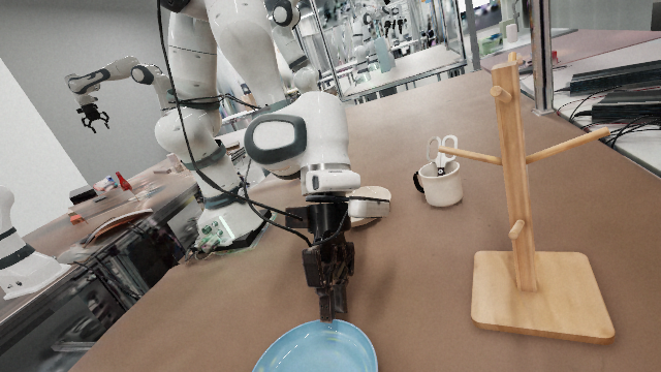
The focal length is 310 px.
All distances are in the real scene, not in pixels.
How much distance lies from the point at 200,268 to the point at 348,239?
436 millimetres

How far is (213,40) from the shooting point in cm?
73.6

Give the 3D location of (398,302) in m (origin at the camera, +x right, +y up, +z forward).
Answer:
(0.117, -0.202, 0.531)

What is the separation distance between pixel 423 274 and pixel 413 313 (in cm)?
9.1

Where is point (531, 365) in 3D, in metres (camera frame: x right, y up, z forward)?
(0.248, -0.221, 0.377)

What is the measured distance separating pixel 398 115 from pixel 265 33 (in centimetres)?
125.8

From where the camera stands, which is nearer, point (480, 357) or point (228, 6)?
point (480, 357)

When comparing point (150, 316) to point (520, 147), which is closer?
point (520, 147)

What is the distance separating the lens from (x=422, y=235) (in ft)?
2.218

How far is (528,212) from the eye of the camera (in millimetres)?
397

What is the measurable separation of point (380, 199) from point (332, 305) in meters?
0.182

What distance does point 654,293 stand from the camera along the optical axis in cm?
40.6

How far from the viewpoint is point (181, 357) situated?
57.9 cm

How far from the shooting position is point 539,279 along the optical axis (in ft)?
1.531

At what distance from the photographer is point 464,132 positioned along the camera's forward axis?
45.16 inches

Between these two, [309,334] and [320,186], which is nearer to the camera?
[320,186]

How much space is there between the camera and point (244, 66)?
1.908ft
